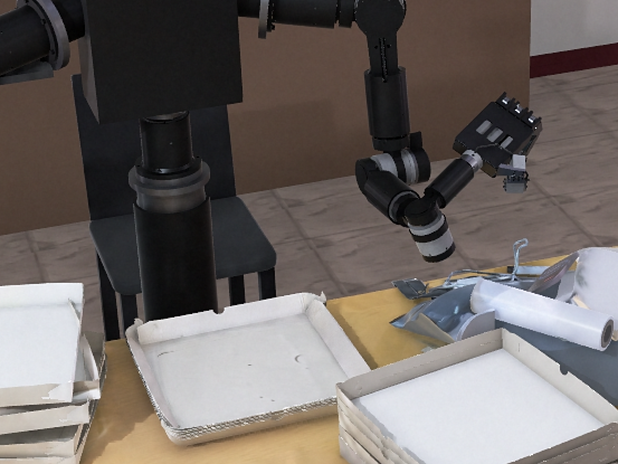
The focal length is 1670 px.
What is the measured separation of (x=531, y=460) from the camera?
2575 millimetres

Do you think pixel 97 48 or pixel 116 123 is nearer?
pixel 97 48

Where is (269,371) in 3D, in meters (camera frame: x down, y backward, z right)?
(0.256, -3.052, -0.072)

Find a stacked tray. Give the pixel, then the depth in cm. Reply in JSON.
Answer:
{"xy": [39, 366], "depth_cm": 286.2}

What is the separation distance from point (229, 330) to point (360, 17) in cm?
64.9

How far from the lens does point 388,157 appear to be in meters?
3.28

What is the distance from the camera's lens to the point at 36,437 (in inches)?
112.16

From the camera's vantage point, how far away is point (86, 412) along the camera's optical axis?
2.79 metres

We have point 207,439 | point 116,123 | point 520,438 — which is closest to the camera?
point 520,438

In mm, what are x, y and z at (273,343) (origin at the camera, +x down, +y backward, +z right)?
(211, -3141, -67)

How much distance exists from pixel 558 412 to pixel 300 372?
0.52m

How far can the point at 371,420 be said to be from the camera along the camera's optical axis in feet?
9.00

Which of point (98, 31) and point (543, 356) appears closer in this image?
point (543, 356)

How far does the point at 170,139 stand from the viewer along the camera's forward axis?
3281 millimetres

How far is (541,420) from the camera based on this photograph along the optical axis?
8.926 ft

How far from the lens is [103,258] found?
4.21 meters

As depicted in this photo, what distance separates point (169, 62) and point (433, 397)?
2.802 feet

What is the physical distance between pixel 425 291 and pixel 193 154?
21.47 inches
